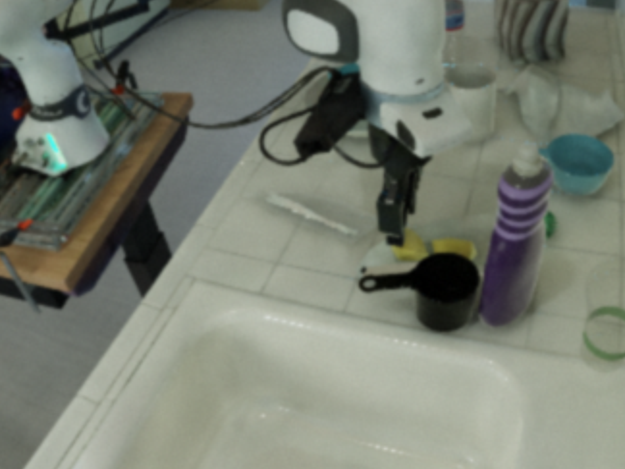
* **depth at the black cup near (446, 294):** 29.8 in.
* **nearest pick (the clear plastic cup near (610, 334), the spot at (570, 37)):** The clear plastic cup near (610, 334).
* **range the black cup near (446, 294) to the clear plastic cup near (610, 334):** 8.7 in.
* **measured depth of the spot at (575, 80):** 41.8 in.
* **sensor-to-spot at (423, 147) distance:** 23.2 in.
